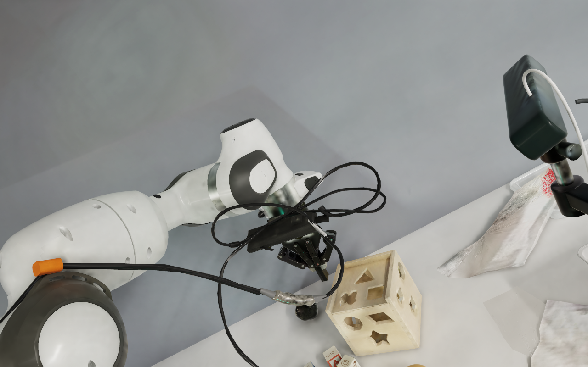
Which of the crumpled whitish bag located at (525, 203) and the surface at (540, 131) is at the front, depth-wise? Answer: The surface at (540, 131).
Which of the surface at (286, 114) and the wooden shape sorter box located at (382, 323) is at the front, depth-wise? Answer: The wooden shape sorter box located at (382, 323).
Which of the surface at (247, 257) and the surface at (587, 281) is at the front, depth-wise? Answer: The surface at (587, 281).
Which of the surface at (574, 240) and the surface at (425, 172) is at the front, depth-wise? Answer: The surface at (574, 240).
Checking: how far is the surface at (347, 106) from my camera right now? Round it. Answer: 109 cm.
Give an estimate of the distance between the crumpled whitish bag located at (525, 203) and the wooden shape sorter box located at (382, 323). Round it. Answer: 45 cm.
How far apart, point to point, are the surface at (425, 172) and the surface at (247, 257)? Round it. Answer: 51 cm.
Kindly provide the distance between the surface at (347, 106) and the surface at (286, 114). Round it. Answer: 15 cm.
